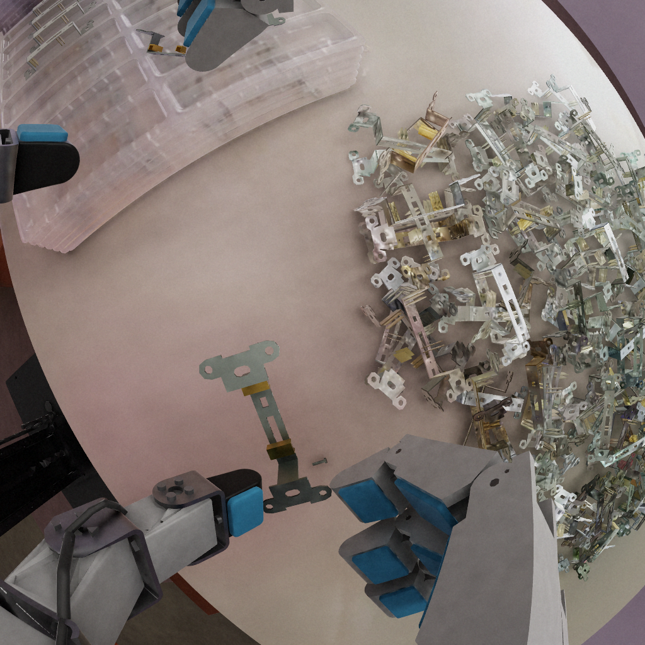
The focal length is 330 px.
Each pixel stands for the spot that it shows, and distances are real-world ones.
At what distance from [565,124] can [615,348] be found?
0.266 metres

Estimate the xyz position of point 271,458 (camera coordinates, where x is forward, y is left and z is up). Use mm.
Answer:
(142, 24, -64)

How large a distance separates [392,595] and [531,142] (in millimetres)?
409

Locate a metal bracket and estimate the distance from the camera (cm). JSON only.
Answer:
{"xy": [455, 392], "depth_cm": 21.6}

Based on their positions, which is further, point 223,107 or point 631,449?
point 631,449

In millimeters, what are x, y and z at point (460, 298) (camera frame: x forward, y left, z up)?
(242, -109, 19)

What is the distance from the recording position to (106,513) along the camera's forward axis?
0.079 m

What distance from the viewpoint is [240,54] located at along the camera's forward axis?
198 mm

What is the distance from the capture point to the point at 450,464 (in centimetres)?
9.2

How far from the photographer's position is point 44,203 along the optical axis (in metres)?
0.191

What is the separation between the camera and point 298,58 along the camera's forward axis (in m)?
0.192

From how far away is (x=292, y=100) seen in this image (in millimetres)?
236

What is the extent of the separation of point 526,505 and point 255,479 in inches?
4.37

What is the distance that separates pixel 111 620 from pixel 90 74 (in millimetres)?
390

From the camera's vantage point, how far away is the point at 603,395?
0.278 meters

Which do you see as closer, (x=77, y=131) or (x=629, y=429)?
(x=77, y=131)

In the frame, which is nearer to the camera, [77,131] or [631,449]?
[77,131]

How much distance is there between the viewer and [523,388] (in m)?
0.273
